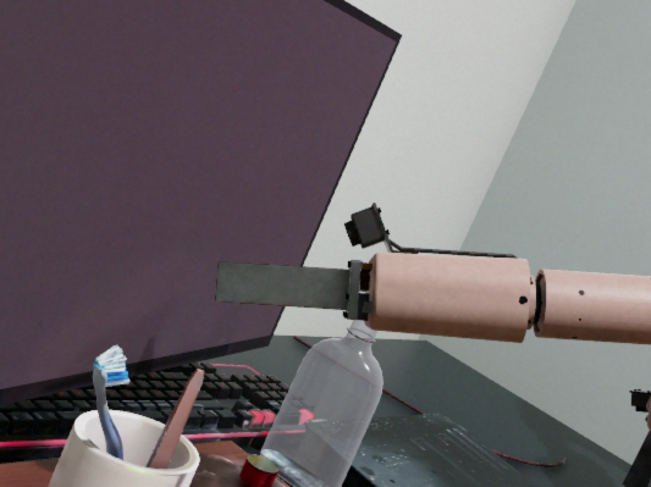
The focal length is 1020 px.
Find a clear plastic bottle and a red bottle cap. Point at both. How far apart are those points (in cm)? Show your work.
Clear plastic bottle: at (342, 408), depth ≈ 92.4 cm
Red bottle cap: at (263, 471), depth ≈ 87.0 cm
Gap in the image plane ≈ 8.1 cm
Depth gap = 92.4 − 87.0 = 5.4 cm
Distance = √(gap in the image plane² + depth gap²) = √(8.1² + 5.4²) = 9.7 cm
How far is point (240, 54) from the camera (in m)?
0.694
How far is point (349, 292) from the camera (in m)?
0.638
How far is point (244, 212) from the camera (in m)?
0.808
